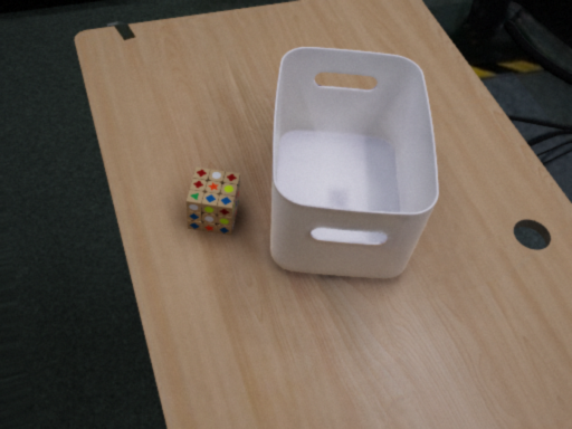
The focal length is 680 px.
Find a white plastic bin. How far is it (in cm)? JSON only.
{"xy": [356, 222], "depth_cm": 72.5}
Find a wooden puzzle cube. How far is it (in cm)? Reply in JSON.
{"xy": [210, 215], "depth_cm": 83.1}
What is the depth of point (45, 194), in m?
1.706
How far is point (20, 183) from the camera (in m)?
1.722
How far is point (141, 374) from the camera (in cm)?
143.7
